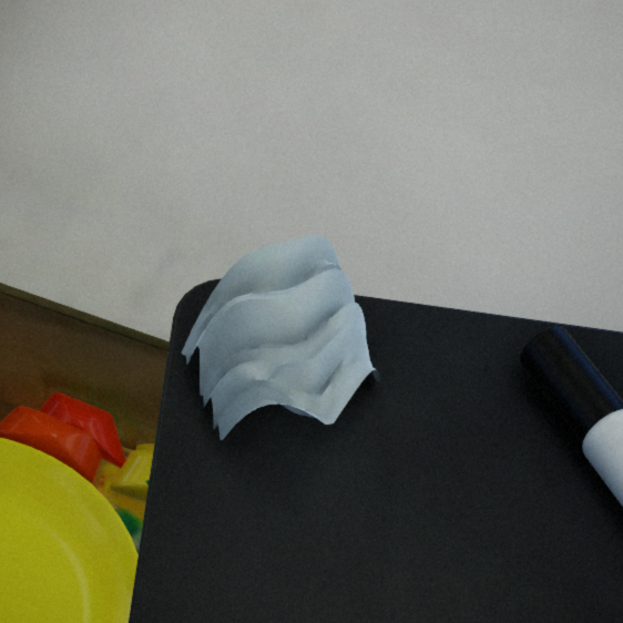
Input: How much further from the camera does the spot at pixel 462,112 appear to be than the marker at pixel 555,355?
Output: 1.06 m
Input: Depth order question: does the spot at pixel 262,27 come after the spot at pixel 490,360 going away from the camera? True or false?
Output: True
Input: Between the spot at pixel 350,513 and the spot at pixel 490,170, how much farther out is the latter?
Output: 1.05 m
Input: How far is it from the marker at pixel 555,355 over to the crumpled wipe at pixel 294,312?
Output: 0.07 m
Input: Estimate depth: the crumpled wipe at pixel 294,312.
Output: 0.60 m
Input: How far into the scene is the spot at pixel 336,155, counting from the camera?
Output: 1.64 m
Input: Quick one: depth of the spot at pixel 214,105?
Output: 1.65 m
